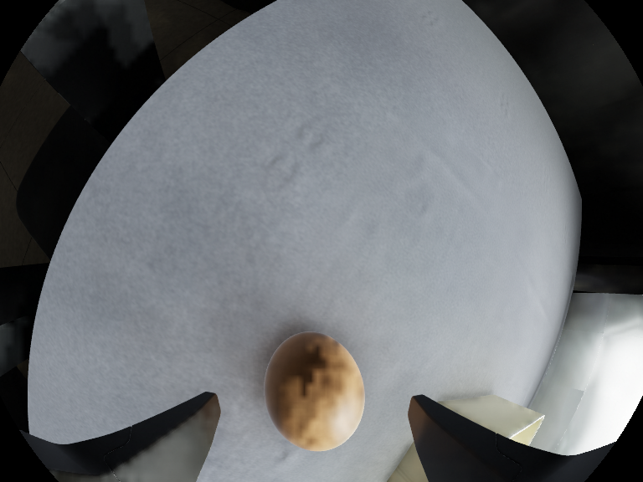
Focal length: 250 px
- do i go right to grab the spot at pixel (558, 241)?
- yes
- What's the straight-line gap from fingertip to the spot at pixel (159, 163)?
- 12.1 cm
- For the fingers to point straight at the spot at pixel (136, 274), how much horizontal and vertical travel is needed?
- left 8.1 cm; up 4.3 cm
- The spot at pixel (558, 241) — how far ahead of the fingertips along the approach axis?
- 18.1 cm
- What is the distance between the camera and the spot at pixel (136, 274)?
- 8.8 cm
